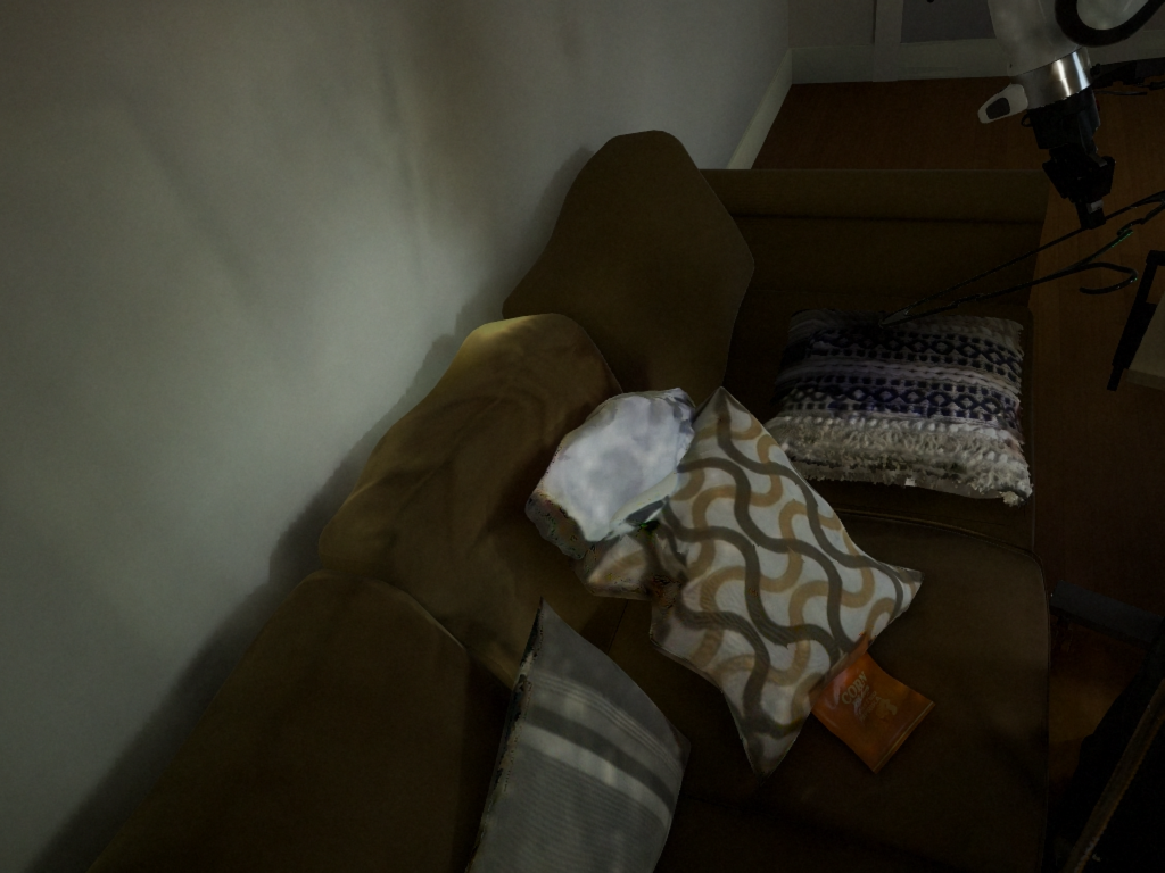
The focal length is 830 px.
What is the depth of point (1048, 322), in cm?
245.0
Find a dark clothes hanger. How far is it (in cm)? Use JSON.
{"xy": [894, 321], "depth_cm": 114.3}
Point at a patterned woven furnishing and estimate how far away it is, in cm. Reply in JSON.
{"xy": [840, 425], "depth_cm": 144.0}
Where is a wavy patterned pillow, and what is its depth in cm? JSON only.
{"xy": [753, 570], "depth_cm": 118.3}
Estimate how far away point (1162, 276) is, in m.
2.508
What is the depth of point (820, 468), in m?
1.453
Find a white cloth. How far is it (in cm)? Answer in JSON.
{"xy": [604, 475], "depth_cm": 123.9}
